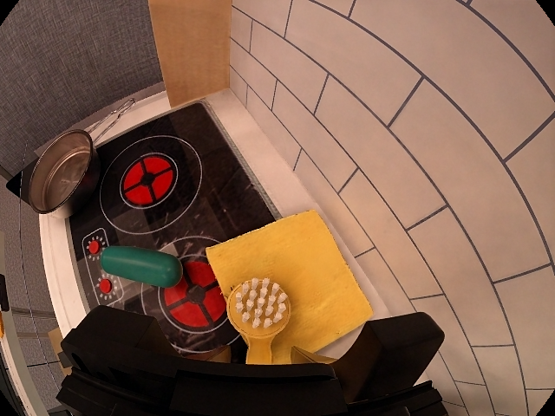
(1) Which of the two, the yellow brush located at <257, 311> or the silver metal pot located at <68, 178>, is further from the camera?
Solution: The silver metal pot is the farther one.
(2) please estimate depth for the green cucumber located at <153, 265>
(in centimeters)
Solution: Estimated at 13.6cm.
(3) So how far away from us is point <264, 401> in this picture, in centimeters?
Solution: Roughly 2.8cm.
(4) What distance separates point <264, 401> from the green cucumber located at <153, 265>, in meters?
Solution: 0.136m or so.
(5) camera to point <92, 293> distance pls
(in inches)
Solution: 5.5in.
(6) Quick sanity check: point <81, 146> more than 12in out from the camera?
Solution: no
